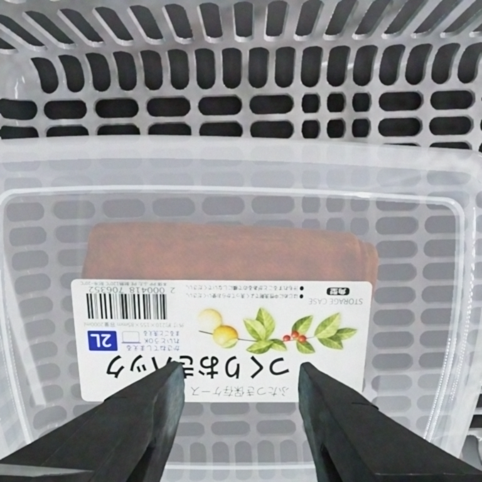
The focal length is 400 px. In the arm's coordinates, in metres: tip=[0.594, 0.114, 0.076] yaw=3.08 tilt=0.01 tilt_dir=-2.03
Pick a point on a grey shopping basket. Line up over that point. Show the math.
Grey shopping basket: at (25, 78)
Where the gripper would land: (237, 343)
Offset right in the image ≈ -0.117 m
Offset up in the image ≈ 0.119 m
Image right, in the arm's axes = (cos(yaw), sin(yaw)) = (cos(3.08), sin(3.08)) = (-0.998, 0.062)
Image up, in the arm's axes = (-sin(yaw), cos(yaw)) = (-0.062, -0.998)
Move = offset right · image right + offset up · image up = -0.117 · (-0.998, 0.062) + 0.119 · (-0.062, -0.998) = (0.109, -0.126) m
New position = tip + move = (0.594, 0.114) + (0.109, -0.126) = (0.703, -0.012) m
Length of the move = √(0.109² + (-0.126)²) = 0.167 m
Lined up already (within 0.02 m)? 0.167 ≥ 0.02, so no
